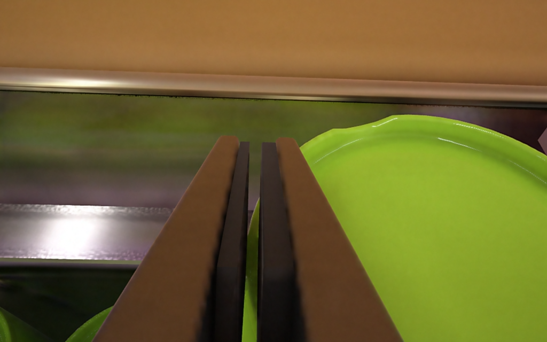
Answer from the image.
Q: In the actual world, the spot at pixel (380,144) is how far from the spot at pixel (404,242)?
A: ~36 millimetres
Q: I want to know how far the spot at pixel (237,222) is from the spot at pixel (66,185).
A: ~220 millimetres
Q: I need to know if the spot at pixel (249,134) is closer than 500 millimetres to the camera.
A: yes
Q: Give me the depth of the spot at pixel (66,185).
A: ~238 millimetres
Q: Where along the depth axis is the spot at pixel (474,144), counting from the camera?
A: ~123 millimetres
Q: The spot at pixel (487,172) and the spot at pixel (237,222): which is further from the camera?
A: the spot at pixel (487,172)
